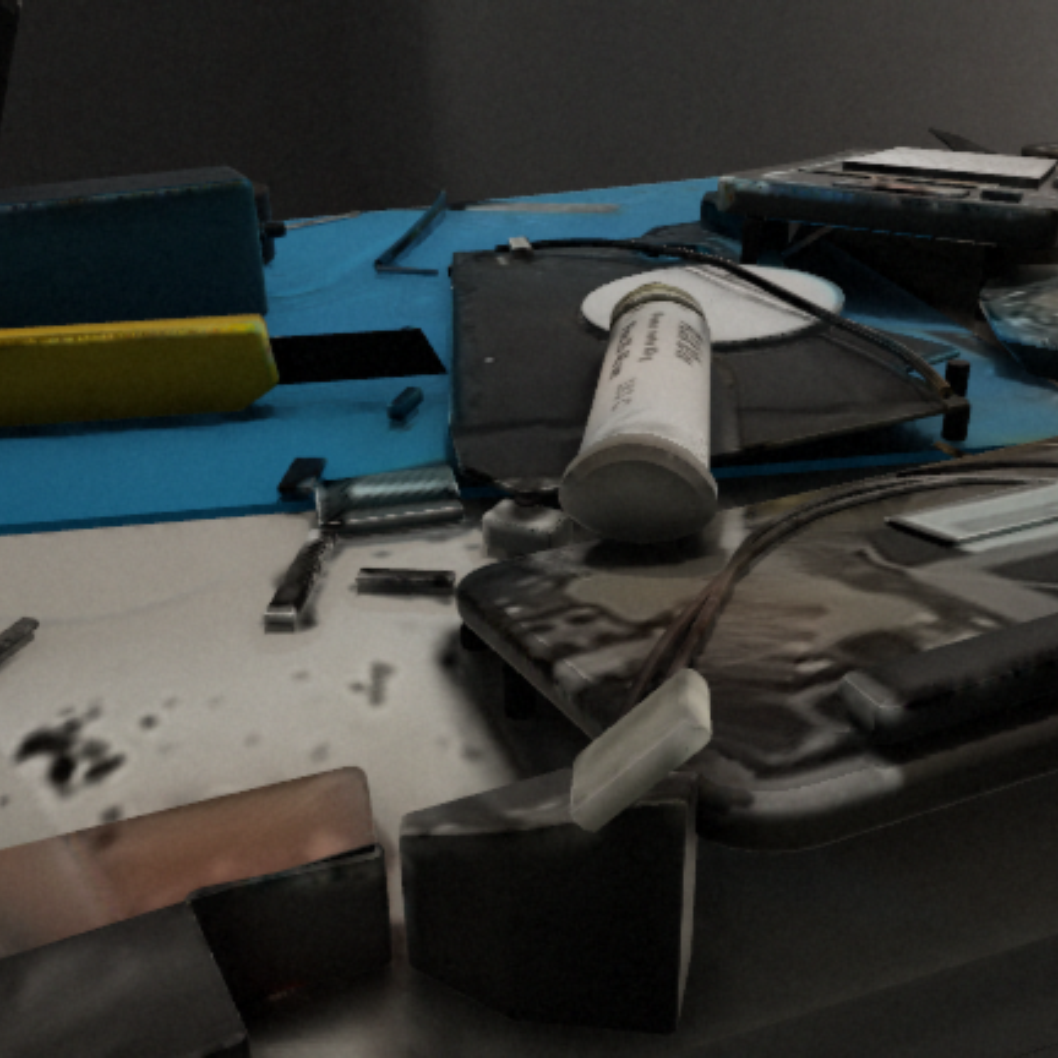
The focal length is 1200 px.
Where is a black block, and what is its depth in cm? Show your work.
Location: (505, 934)
Edge pixels: (399, 827), (695, 853)
Apparent size = √((695 − 399)² + (853 − 827)²) = 297 px
Actual size ≈ 2.6 cm
Distance = focal length × actual size ÷ apparent size = 1200 × 2.6 ÷ 297 = 10.5 cm
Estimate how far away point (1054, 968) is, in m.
0.115
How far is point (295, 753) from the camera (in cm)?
14.2
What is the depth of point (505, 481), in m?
0.192
